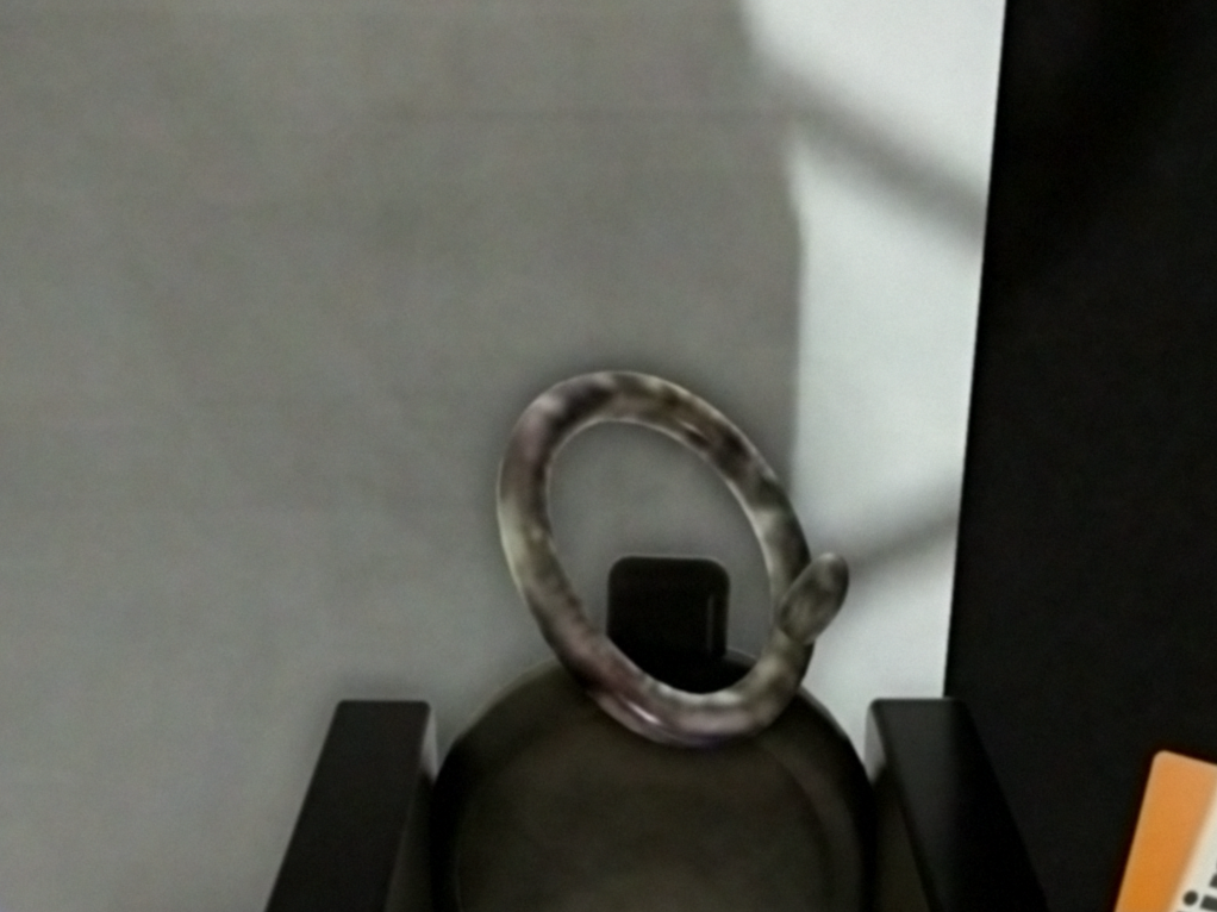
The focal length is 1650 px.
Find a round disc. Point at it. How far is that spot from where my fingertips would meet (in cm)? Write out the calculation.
Where the fingertips would meet: at (651, 815), depth ≈ 12.6 cm
Round disc: at (728, 844), depth ≈ 11.5 cm
Forward = object depth - fingertip depth = 11.5 - 12.6 = -1.1 cm
Right of the fingertips ≈ 0.5 cm
Down from the fingertips ≈ 0.0 cm
Straight-line distance = sqrt(forward^2 + right^2 + down^2) = sqrt((-1.1)^2 + 0.5^2 + 0.0^2) = 1.2 cm
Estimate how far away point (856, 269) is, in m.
0.132
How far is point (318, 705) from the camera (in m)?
0.146
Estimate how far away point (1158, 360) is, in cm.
15.2
